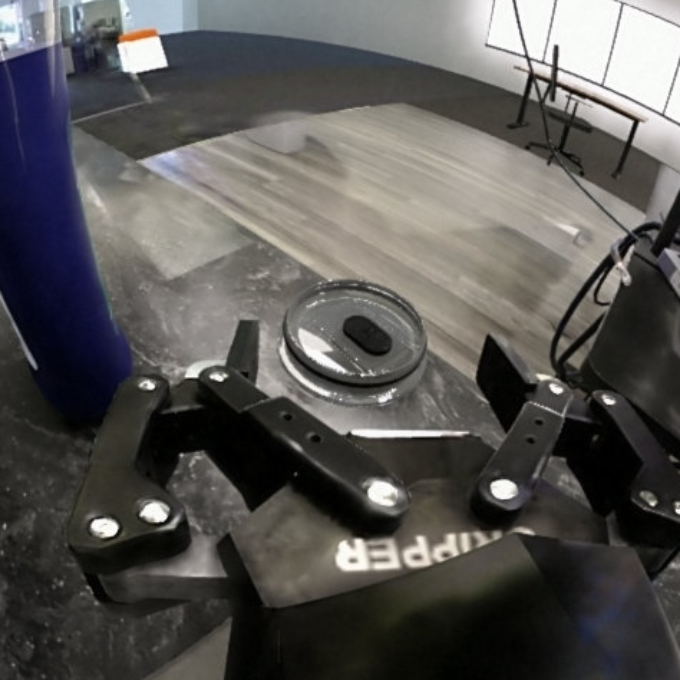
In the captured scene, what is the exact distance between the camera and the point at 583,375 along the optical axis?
296 millimetres

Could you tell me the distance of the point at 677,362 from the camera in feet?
1.008

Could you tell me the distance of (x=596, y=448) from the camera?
5.09 inches

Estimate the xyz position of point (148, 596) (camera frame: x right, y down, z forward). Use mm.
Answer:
(-36, 51, 68)

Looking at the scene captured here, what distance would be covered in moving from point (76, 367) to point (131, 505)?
0.380ft

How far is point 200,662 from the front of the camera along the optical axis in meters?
0.155

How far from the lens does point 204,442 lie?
0.367 feet

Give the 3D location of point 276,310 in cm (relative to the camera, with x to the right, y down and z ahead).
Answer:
(-4.1, -1.9, 27.2)

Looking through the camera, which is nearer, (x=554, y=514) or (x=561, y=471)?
(x=554, y=514)

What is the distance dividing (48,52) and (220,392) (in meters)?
0.126

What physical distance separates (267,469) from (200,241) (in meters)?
0.263

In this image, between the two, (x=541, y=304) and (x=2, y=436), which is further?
(x=541, y=304)

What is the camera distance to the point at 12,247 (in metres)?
0.109

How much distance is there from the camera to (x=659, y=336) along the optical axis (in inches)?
12.97

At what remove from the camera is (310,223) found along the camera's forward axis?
81.37 inches

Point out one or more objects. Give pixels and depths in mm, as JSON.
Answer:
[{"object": "clear lid", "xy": [378, 347], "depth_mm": 231}]

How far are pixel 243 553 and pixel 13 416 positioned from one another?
20.1cm

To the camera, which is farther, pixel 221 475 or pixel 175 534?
pixel 221 475
